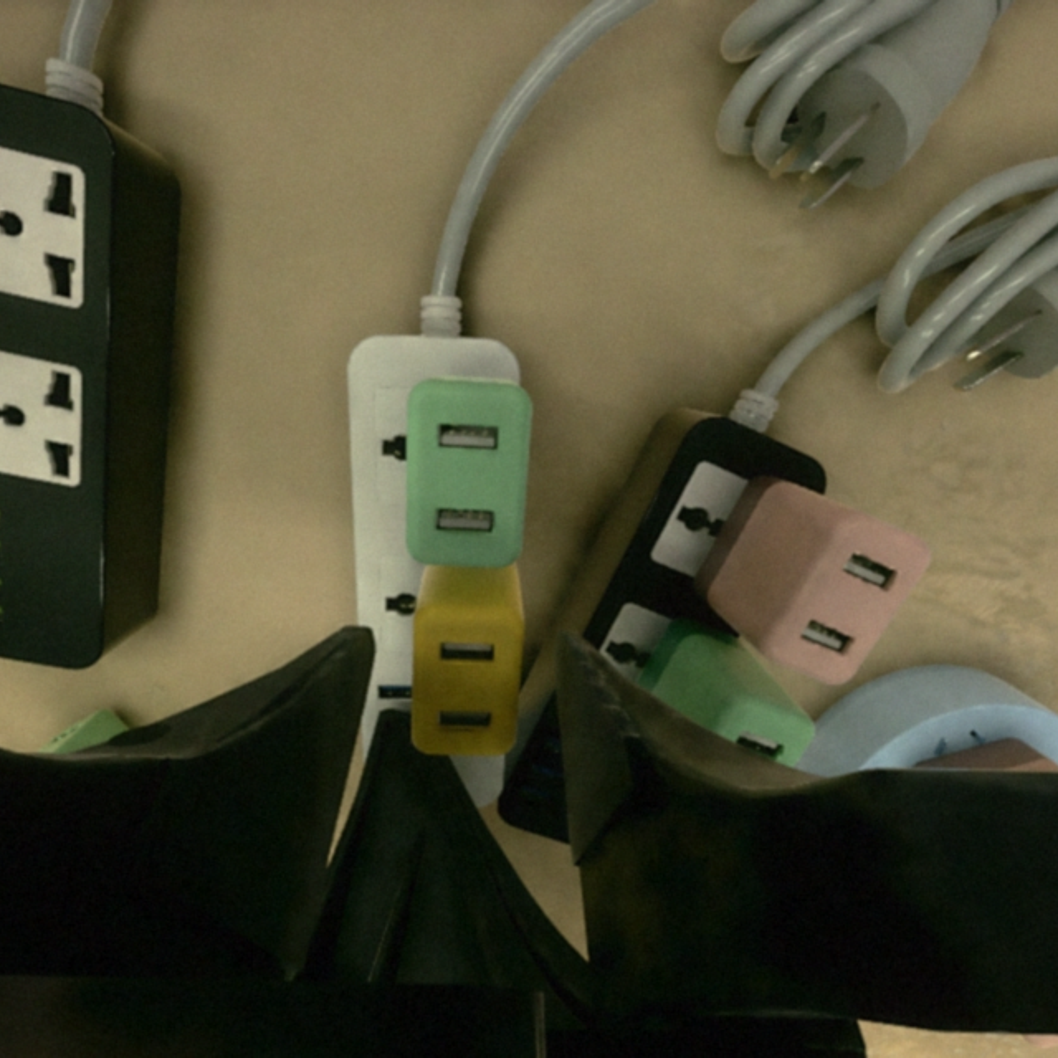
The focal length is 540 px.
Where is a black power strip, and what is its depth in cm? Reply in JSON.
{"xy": [55, 321], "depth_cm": 14.5}
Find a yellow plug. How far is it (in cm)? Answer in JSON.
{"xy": [465, 663], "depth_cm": 12.6}
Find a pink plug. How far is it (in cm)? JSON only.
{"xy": [825, 617], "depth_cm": 12.5}
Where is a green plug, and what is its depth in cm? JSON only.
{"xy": [488, 435], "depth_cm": 11.6}
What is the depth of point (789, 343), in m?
0.18
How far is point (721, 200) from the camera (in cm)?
17.0
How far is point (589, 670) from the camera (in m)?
0.11
